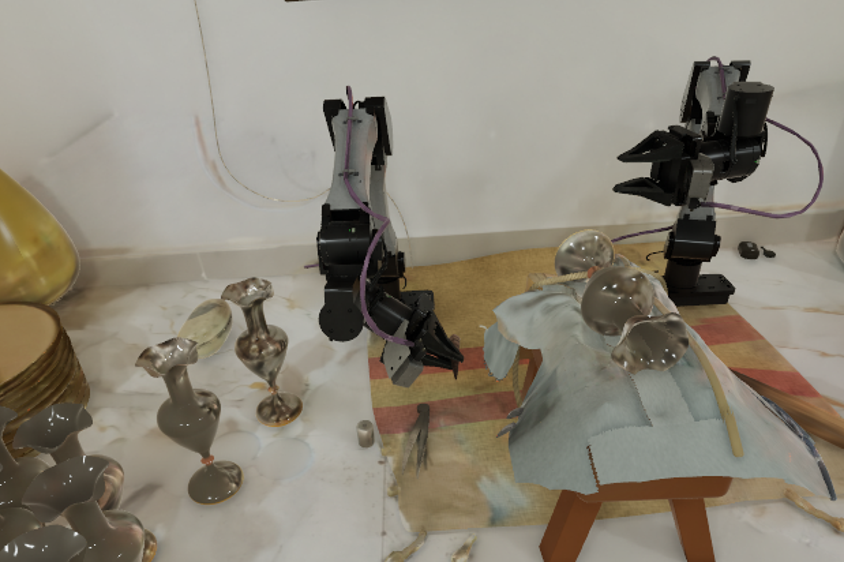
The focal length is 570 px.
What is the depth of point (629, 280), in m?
0.664
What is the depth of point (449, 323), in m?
1.196
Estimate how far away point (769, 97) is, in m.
0.777
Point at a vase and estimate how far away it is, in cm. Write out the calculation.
Pixel: (621, 306)
Opposite edges: (590, 327), (647, 278)
Size in pixels = √((647 − 590)² + (327 − 278)²) = 75 px
Actual size ≈ 8.5 cm
Distance from the camera = focal length × actual size / size in pixels = 570 × 8.5 / 75 = 64.6 cm
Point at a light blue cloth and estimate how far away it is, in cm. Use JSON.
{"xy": [719, 429], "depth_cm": 56.5}
